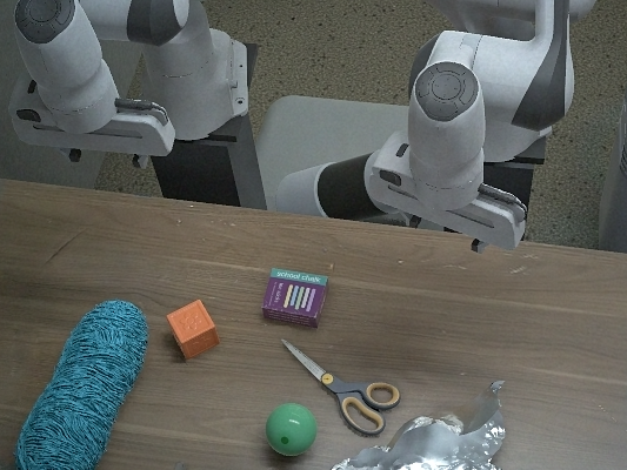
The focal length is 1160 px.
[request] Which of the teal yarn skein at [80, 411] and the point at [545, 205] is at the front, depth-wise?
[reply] teal yarn skein at [80, 411]
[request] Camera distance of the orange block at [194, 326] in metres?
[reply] 1.66
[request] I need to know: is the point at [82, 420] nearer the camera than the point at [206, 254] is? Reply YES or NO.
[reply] YES
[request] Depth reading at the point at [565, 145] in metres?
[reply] 2.91
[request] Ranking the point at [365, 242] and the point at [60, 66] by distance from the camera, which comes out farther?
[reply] point at [365, 242]
